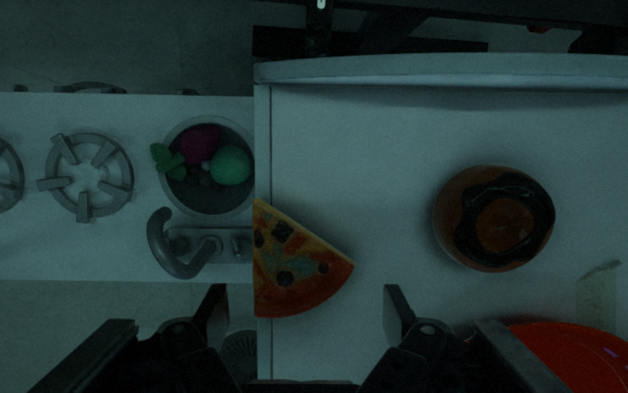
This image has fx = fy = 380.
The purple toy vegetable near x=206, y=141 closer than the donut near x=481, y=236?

no

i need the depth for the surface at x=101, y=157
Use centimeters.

~56.6 cm

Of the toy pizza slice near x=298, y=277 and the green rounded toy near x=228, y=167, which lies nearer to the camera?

the toy pizza slice

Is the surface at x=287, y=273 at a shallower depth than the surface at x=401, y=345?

no

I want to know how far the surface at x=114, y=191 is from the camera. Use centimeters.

~57.5 cm

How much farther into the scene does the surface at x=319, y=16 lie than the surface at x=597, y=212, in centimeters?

~3.7 cm

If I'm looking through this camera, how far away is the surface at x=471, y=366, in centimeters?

~12.1 cm

